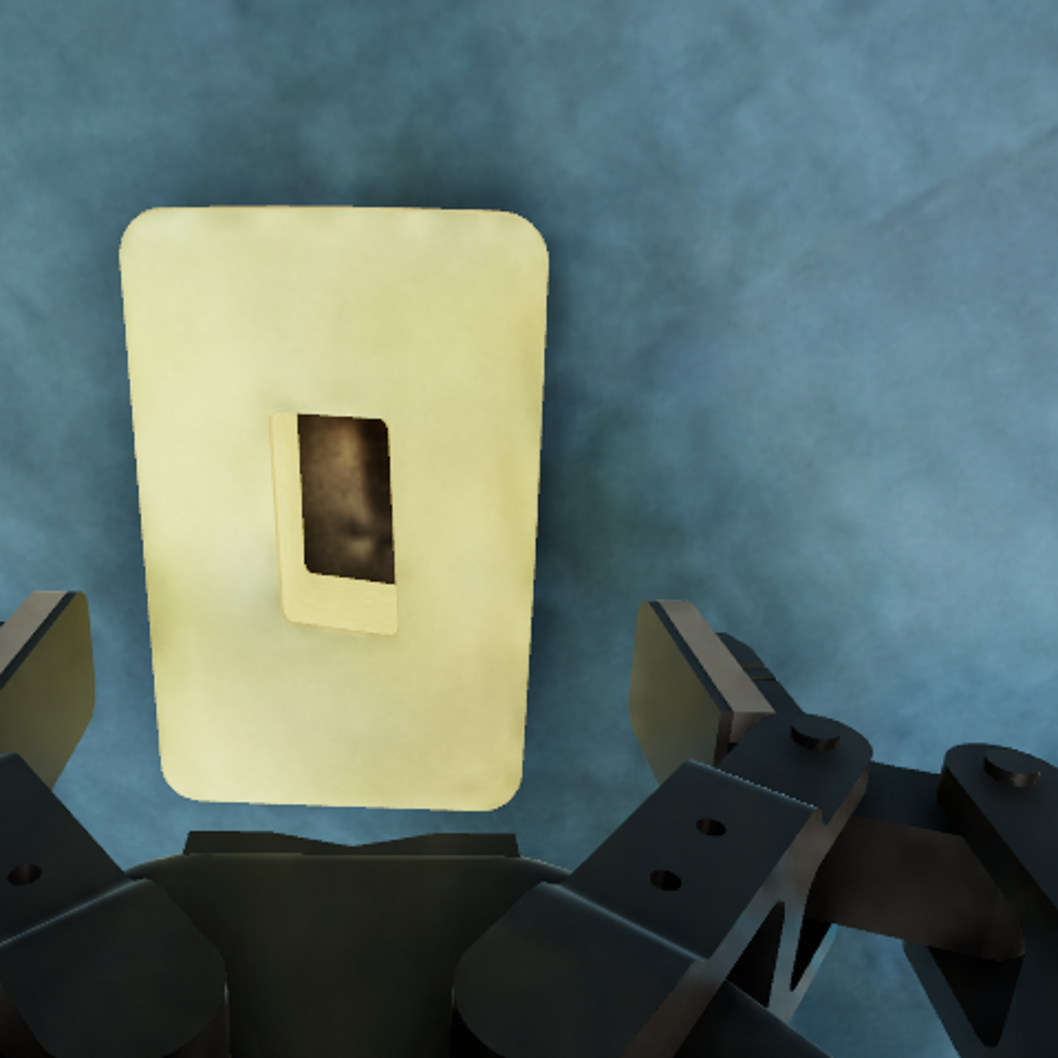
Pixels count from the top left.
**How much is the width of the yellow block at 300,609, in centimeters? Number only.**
6.9

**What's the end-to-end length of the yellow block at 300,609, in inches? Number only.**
4.2

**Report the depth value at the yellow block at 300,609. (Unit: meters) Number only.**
0.179

